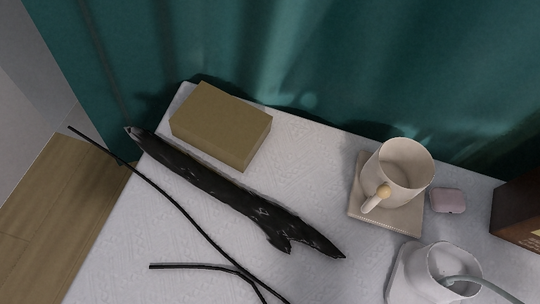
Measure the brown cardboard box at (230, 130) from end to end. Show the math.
Actual size ~ 16.7 cm
Endpoints: (182, 104), (260, 146)
Apparent size = sqrt((260 - 182)**2 + (146 - 104)**2) = 89 px
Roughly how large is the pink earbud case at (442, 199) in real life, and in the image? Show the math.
Actual size ~ 6.1 cm
Endpoints: (430, 198), (464, 201)
Apparent size = sqrt((464 - 430)**2 + (201 - 198)**2) = 34 px
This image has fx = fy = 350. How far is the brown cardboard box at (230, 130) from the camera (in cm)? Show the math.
Distance from the camera = focal length * actual size / apparent size = 350 * 16.7 / 89 = 65.7 cm
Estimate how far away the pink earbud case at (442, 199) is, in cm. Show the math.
Distance from the camera = focal length * actual size / apparent size = 350 * 6.1 / 34 = 62.8 cm
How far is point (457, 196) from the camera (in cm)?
66.1
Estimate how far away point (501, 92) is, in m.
0.532
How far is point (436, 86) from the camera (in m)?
0.562
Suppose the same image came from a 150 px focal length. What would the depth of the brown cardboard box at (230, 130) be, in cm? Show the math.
Distance from the camera = focal length * actual size / apparent size = 150 * 16.7 / 89 = 28.1 cm
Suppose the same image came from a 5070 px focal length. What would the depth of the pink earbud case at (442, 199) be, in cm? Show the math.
Distance from the camera = focal length * actual size / apparent size = 5070 * 6.1 / 34 = 909.6 cm
